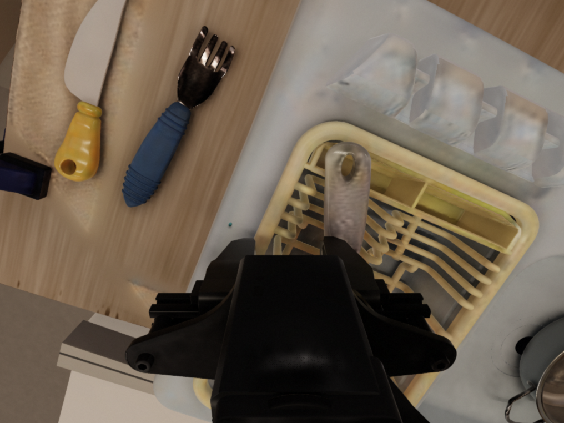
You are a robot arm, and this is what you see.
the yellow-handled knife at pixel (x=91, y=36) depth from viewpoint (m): 0.22
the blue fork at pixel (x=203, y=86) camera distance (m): 0.23
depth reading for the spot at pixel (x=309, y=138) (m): 0.15
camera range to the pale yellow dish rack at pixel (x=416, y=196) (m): 0.16
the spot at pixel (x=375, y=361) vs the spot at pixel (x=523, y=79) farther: spot at pixel (x=523, y=79)
